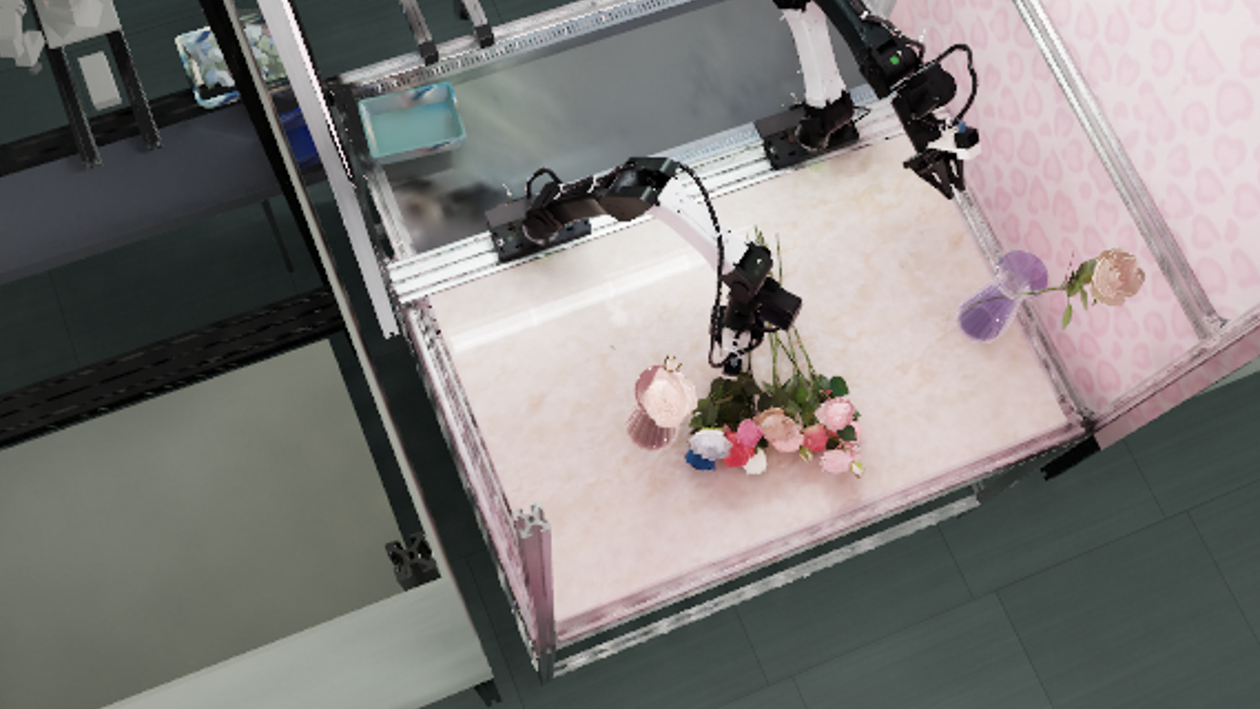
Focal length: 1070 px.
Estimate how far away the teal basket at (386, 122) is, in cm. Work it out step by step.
Physical size ≈ 19.7 cm
Opposite edges: (365, 134), (460, 113)
Size in the image = √((460 − 365)² + (134 − 113)²) = 97 px
Distance from the camera = focal length × physical size / size in the image = 1070 × 19.7 / 97 = 217.3 cm
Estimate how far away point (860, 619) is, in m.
2.805
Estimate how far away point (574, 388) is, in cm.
210.7
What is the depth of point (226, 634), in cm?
195.1
